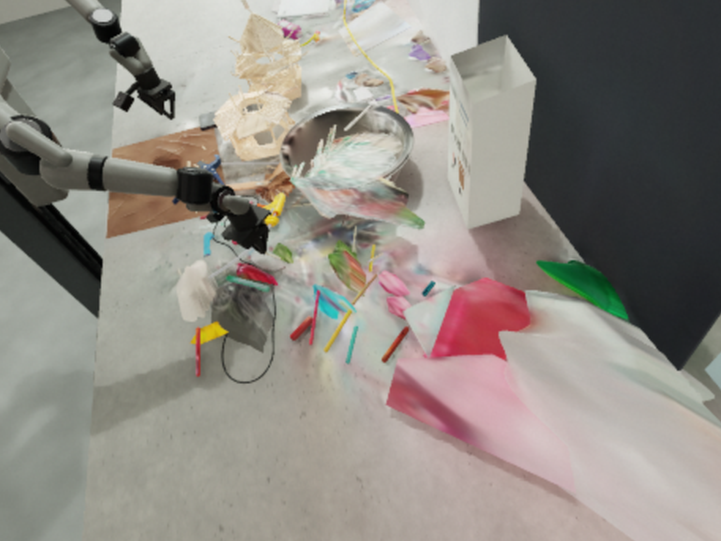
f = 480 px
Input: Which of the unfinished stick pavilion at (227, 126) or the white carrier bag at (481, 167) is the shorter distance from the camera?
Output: The white carrier bag.
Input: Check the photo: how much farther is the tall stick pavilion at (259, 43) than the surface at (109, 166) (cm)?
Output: 52.6 cm.
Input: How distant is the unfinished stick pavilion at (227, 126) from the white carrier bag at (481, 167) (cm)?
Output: 71.3 cm.
